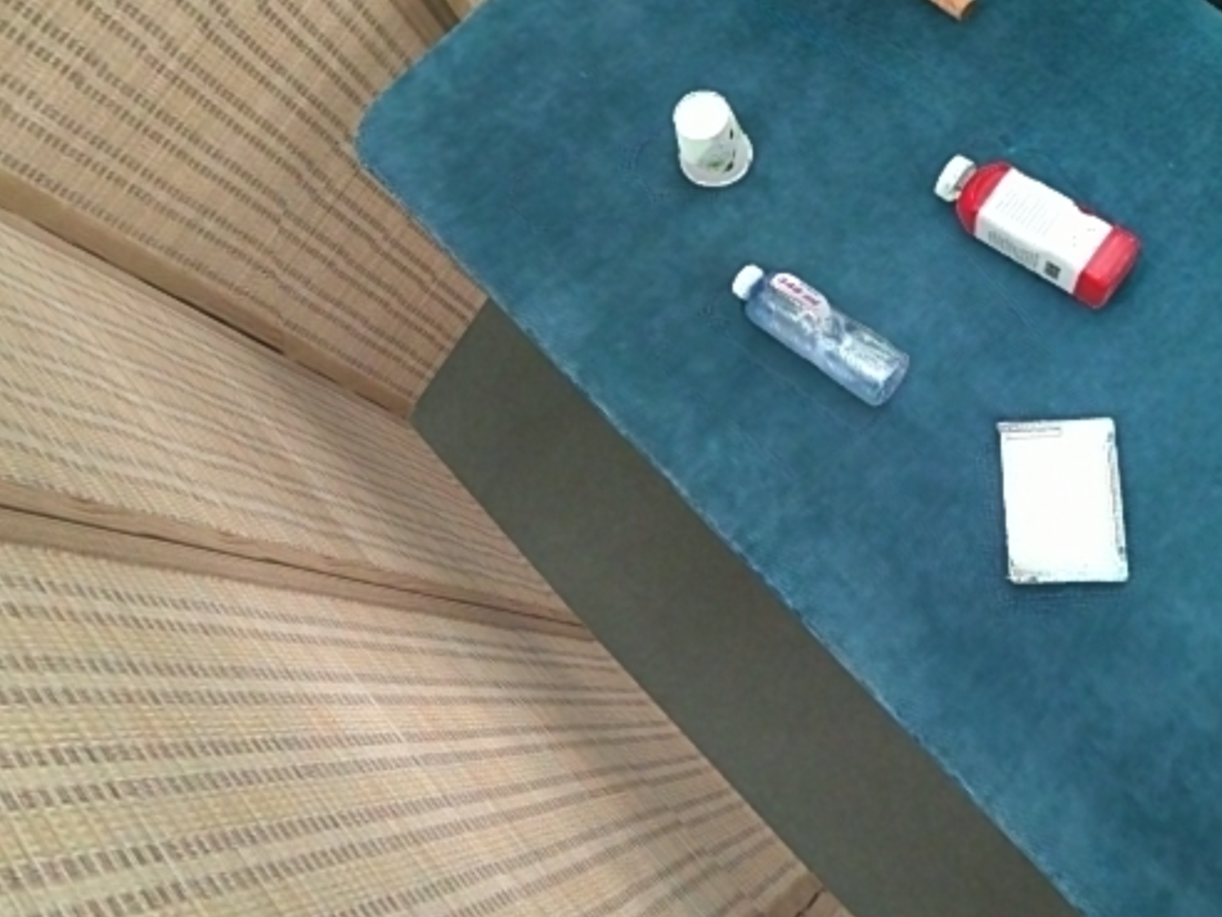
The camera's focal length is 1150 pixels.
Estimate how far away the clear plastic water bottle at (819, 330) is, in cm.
107.9
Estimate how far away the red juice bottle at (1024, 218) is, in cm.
105.6
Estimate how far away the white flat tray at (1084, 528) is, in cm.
102.8
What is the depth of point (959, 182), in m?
1.08
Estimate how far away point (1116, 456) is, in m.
1.02
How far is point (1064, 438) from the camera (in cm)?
103.4
